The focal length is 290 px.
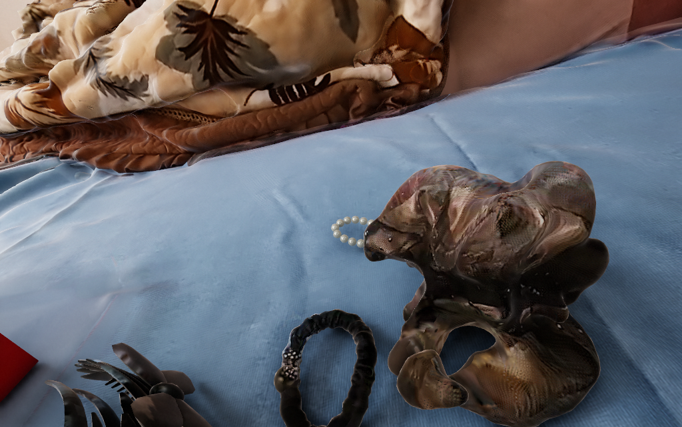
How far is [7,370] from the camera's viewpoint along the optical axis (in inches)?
6.51

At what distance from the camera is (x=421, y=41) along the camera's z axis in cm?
38.4

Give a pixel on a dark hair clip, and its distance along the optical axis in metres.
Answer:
(169, 389), 0.116 metres

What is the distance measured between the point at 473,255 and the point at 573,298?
0.049m

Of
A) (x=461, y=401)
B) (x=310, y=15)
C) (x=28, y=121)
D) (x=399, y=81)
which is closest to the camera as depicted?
(x=461, y=401)

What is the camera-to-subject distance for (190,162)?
0.450 metres

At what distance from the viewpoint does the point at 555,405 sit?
10.0cm

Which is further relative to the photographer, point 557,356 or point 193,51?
point 193,51

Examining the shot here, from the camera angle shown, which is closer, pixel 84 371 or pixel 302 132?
pixel 84 371

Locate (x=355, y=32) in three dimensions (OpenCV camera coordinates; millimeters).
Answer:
(19, -240, 387)

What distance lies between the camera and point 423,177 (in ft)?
0.412

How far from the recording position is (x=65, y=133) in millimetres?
541

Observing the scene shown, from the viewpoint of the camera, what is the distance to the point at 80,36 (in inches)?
16.96

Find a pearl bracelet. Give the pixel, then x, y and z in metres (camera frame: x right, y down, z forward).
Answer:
(355, 219), at (0.010, 0.005, 0.209)

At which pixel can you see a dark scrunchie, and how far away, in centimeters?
[522, 247], 9.2 centimeters

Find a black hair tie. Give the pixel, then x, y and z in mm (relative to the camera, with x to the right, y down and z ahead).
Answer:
(353, 414), at (5, 76, 110)

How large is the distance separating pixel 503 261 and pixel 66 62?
578mm

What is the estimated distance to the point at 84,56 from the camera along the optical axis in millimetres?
410

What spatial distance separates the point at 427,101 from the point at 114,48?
441mm

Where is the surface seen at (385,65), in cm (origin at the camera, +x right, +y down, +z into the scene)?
(6.1, -20.2, 40.0)

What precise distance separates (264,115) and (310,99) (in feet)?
0.227
